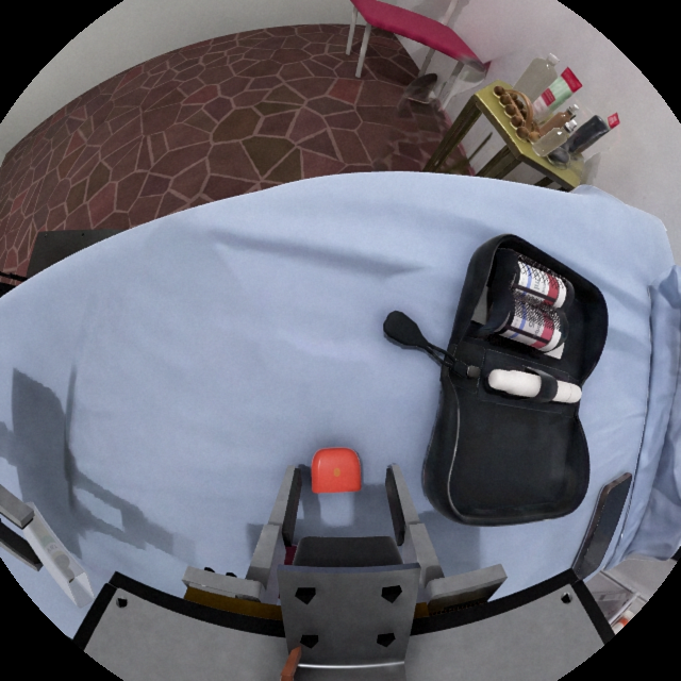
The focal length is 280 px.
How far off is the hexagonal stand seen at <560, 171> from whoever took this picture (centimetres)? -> The camera is 41.7 cm from the hexagonal stand seen at <560, 171>.
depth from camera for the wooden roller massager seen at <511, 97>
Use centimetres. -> 39.9 cm from the camera.
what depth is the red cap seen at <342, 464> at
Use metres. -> That's 0.143 m.
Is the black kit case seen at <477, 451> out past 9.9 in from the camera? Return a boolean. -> False
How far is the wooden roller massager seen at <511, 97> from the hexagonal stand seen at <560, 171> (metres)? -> That's roughly 0.223 m.
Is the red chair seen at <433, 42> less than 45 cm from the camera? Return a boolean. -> False
